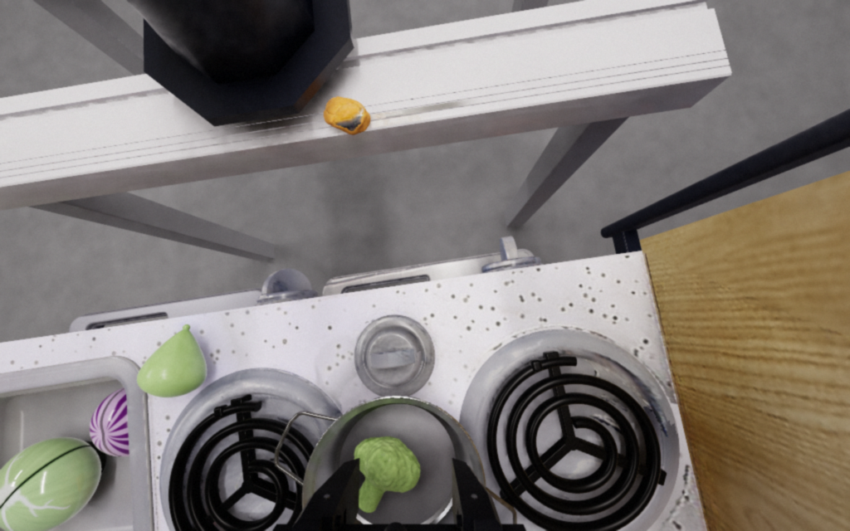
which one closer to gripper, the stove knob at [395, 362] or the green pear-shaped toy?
The stove knob.

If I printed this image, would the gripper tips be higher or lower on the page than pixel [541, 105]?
Lower.

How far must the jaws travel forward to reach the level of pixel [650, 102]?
About 6.0 cm.

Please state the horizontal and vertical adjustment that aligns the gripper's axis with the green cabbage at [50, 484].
Left by 28.1 cm, then down by 4.6 cm.

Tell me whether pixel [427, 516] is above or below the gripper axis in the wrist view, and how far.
Down by 4.0 cm.

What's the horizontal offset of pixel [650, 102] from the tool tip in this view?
Right by 19.3 cm.

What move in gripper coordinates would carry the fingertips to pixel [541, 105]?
Right by 10.0 cm, then up by 24.4 cm, then forward by 4.7 cm.

